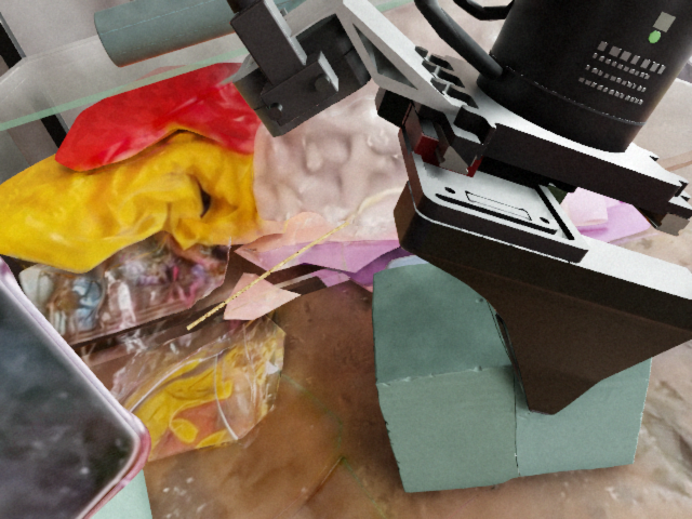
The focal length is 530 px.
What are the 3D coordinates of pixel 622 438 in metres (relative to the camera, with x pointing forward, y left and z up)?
(0.230, -0.121, -0.078)

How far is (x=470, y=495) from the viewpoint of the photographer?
25.2 cm

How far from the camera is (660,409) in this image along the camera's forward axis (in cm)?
26.4

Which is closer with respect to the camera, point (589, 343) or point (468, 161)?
point (468, 161)

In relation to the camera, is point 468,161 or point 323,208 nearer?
point 468,161

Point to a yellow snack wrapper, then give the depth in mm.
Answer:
[180,397], 342 mm

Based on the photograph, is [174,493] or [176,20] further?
[176,20]

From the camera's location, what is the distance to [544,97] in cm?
16.0

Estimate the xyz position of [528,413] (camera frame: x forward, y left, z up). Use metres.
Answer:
(0.222, -0.077, -0.065)

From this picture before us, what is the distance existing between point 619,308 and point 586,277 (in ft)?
0.057

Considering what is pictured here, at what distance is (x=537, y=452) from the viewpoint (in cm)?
23.7

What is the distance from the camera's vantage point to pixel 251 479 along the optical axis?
28.7 centimetres

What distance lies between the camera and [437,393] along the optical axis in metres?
0.214

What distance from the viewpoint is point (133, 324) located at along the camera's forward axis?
38.9 cm

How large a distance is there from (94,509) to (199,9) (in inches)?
11.89

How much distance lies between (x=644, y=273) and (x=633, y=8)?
0.075 m

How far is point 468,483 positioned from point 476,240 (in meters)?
0.159

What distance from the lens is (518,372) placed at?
0.664 ft
